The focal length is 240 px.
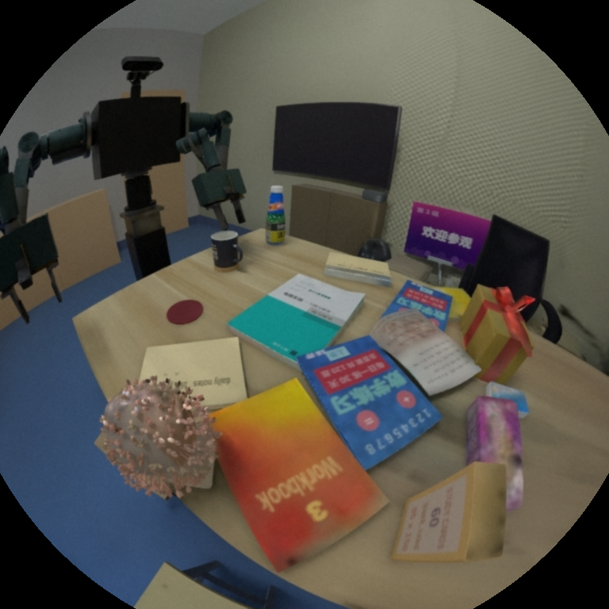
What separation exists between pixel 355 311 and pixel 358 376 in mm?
201

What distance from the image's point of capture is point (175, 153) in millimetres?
671

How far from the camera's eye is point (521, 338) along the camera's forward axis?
318 millimetres

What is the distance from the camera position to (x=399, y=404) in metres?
0.33

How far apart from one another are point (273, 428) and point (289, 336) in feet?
0.63

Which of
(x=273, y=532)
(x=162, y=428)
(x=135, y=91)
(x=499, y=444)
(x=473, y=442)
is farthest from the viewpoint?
(x=135, y=91)

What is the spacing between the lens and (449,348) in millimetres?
427

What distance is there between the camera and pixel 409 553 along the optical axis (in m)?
0.13

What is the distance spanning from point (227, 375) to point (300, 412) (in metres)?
0.13

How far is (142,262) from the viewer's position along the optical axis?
0.76 meters

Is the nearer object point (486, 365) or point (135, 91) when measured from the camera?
point (486, 365)

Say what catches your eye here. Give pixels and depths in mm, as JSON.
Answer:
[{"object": "flower pot", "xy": [176, 443], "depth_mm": 148}, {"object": "gold gift box", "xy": [490, 324], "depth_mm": 367}, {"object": "blue book", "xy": [371, 402], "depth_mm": 330}, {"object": "orange book", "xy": [289, 482], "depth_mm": 230}, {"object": "tan box", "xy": [449, 525], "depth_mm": 114}, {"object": "black mug", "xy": [225, 259], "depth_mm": 638}]

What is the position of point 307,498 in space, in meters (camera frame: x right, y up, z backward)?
(0.003, -0.225, -0.215)

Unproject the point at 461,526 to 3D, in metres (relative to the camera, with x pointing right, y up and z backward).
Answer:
(0.123, -0.174, -0.100)

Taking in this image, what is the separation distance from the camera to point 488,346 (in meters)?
0.35

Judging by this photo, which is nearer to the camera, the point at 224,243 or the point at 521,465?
the point at 521,465

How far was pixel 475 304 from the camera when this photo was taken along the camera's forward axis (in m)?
0.47

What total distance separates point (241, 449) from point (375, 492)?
0.18 meters
